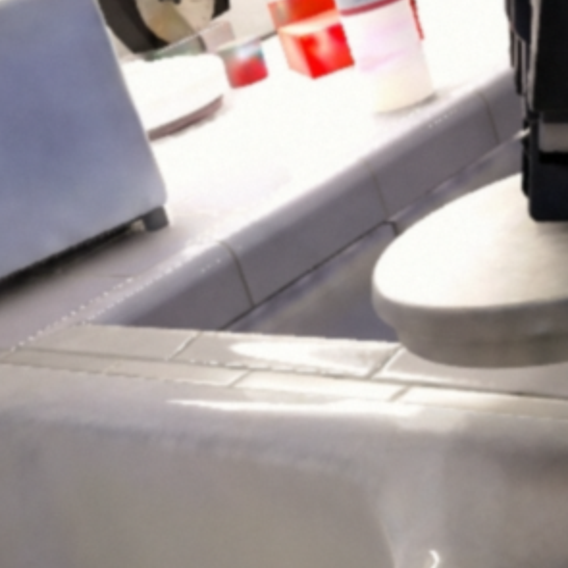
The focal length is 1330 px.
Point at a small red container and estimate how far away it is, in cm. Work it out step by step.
Location: (245, 72)
Endpoints: (235, 40), (250, 84)
Apparent span = √((250 − 235)² + (84 − 40)²) = 46 px
Physical span ≈ 5.3 cm
Distance = focal length × physical span ÷ apparent span = 1330 × 5.3 ÷ 46 = 153.2 cm
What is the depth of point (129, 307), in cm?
88.0
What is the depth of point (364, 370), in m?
0.654
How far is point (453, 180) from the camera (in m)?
1.150
